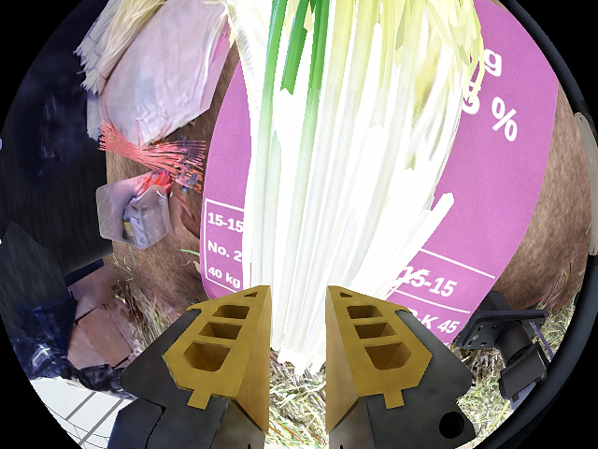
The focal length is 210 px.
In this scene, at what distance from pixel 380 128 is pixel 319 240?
2.86 inches

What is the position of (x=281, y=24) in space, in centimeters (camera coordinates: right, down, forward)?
(-1.1, -12.2, 9.1)

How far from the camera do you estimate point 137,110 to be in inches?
16.37

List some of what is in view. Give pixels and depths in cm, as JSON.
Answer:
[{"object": "translucent plastic bag", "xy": [139, 225], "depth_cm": 41.4}, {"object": "yellow-green stalk", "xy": [391, 7], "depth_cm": 6.8}]

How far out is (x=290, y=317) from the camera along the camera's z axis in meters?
0.15

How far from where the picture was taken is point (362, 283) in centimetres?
11.6

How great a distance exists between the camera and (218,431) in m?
0.02

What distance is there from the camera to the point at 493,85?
10.8 cm

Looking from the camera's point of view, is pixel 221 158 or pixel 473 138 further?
pixel 221 158

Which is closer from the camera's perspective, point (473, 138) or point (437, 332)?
point (473, 138)

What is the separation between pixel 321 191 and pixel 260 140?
4.7 centimetres

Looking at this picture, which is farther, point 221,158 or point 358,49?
point 221,158

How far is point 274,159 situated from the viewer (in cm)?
12.0

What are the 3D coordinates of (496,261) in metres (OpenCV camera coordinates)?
(0.214, 0.040, 0.161)

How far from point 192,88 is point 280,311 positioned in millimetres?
460

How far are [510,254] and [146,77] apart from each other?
803 mm

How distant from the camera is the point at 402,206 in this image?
94 millimetres

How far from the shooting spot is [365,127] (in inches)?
4.22
